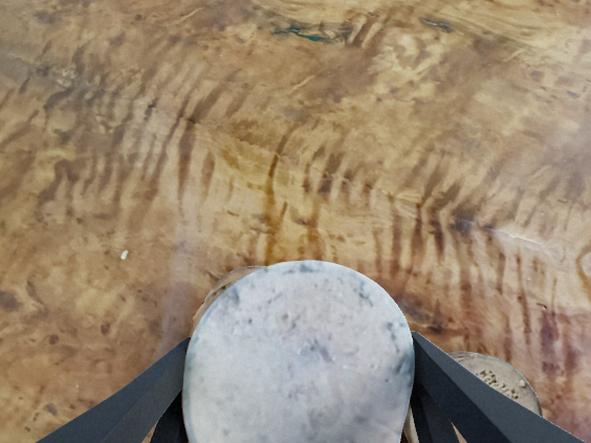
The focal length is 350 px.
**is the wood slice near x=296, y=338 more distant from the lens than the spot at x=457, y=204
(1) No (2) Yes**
1

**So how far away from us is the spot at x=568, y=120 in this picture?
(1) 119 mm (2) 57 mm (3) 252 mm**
3

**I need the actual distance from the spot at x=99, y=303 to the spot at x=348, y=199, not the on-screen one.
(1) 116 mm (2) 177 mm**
2

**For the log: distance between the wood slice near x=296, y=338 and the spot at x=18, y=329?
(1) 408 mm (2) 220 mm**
2

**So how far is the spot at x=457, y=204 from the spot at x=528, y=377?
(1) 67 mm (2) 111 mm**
2

